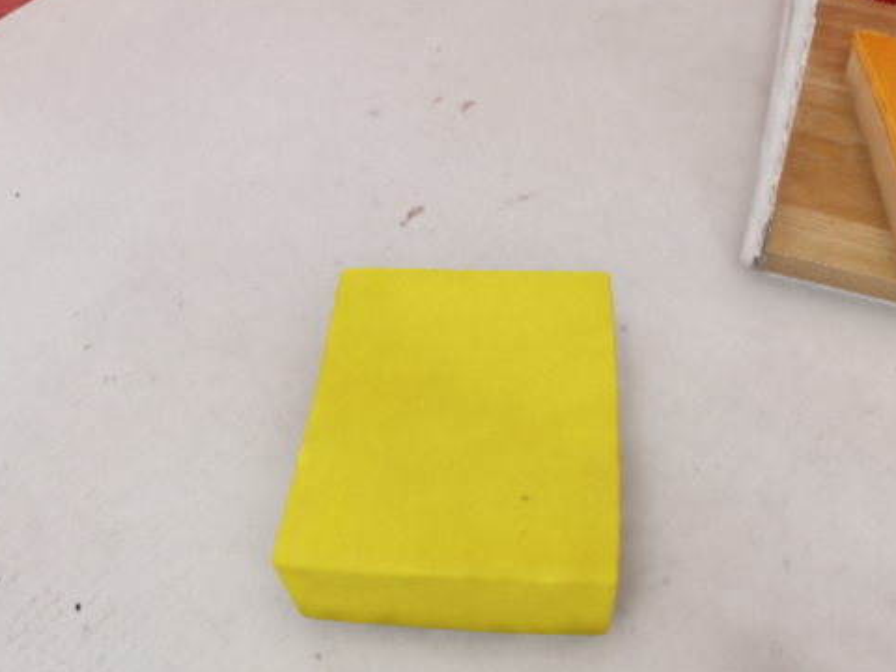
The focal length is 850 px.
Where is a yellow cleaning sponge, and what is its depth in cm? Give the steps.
Location: (428, 488)
Edges: (300, 446), (619, 454)
Size in the image = √((619 − 300)² + (454 − 446)²) = 319 px
Real size ≈ 6.7 cm
Depth = focal length × real size ÷ size in the image = 850 × 6.7 ÷ 319 = 17.9 cm
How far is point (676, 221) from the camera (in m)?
0.264
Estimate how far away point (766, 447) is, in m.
0.208
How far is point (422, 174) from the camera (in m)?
0.283
